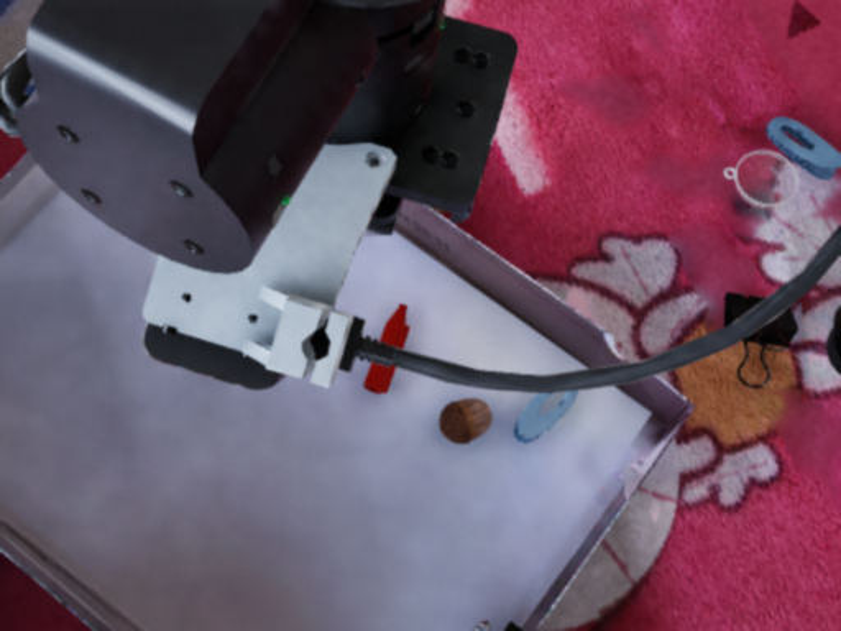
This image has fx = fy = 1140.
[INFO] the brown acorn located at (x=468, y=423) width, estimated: 0.9 inches
